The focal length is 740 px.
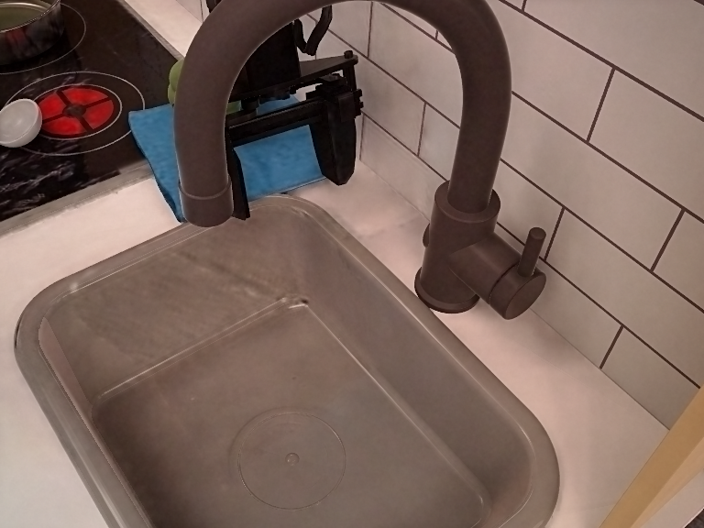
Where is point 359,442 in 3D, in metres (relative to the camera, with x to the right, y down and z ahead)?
(0.004, 0.099, 0.408)

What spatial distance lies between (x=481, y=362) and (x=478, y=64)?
5.87 inches

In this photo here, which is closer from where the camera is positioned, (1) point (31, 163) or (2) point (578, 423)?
(2) point (578, 423)

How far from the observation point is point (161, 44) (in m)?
0.544

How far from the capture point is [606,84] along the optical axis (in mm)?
294

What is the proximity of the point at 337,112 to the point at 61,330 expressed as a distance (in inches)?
7.28

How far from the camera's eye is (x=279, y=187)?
44.0 centimetres

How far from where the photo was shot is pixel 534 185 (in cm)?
35.2

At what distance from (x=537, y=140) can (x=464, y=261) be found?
0.066 metres

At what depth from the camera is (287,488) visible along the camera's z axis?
0.387 metres

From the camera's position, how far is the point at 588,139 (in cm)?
31.3

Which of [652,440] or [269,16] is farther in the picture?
[652,440]

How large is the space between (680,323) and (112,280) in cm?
28.0

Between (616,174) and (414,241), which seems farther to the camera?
(414,241)

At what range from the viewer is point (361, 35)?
1.355 ft

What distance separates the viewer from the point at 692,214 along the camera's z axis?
28.7cm

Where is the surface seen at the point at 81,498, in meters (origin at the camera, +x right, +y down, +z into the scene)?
(-0.115, 0.099, 0.312)
